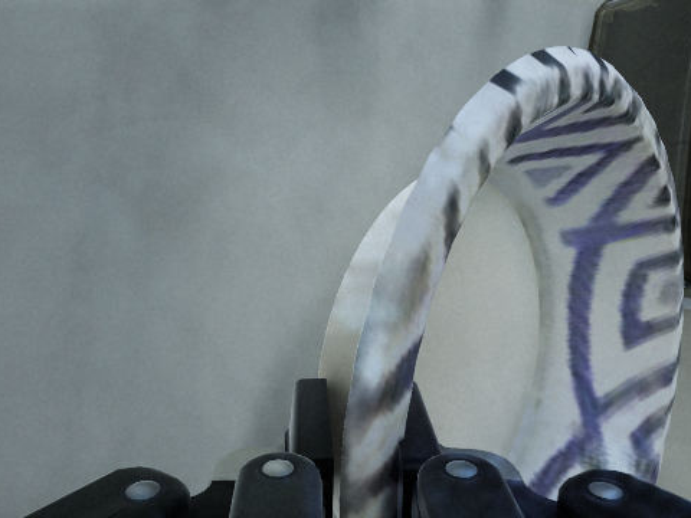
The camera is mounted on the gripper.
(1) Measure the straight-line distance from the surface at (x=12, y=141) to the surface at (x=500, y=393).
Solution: 146 millimetres
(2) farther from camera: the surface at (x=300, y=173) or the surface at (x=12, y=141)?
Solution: The surface at (x=300, y=173)
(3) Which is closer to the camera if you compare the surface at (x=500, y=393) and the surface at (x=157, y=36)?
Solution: The surface at (x=157, y=36)
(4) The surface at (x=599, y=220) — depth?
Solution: 207 millimetres
